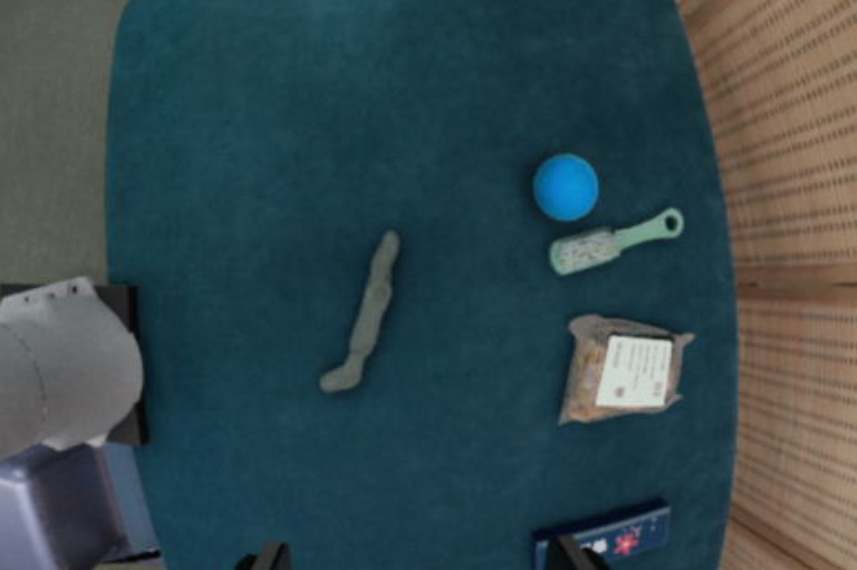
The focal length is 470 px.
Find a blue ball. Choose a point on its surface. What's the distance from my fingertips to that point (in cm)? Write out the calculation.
Where the fingertips would meet: at (419, 561), depth ≈ 12.5 cm
Blue ball: at (566, 184), depth ≈ 38.7 cm
Forward = object depth − fingertip depth = 38.7 − 12.5 = 26.2 cm
Right of the fingertips ≈ 14.2 cm
Down from the fingertips ≈ -15.0 cm
Straight-line distance = √(forward² + right² + down²) = √(26.2² + 14.2² + (-15.0)²) = 33.4 cm
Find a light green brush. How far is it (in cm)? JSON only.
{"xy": [582, 244], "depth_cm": 42.5}
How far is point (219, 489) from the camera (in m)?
0.419
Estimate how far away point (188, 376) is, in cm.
42.9
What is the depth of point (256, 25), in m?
0.461
